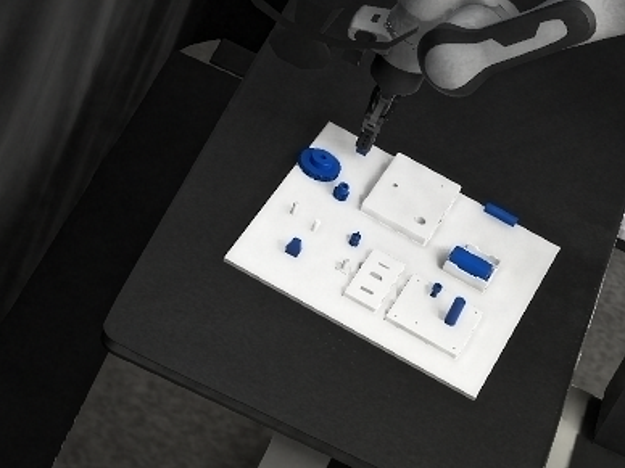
- the spot at pixel (113,412) or the large blue cylinder near (471,262) in front: The large blue cylinder near (471,262)
- depth reading for the white task board near (408,261): 11.1 ft
- the spot at pixel (577,111) depth value: 12.5 ft
